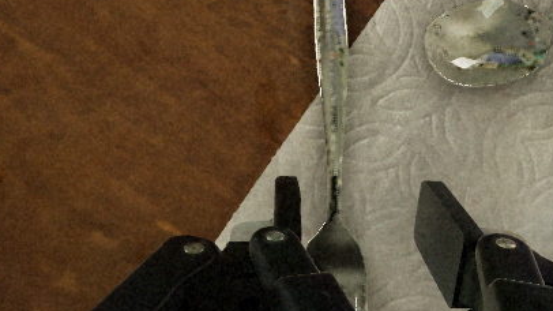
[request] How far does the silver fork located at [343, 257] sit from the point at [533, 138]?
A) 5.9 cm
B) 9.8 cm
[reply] B)
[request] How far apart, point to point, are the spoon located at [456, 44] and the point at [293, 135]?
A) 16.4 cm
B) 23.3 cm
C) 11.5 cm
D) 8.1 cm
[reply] D)
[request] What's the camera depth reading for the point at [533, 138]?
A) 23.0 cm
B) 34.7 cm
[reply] A)
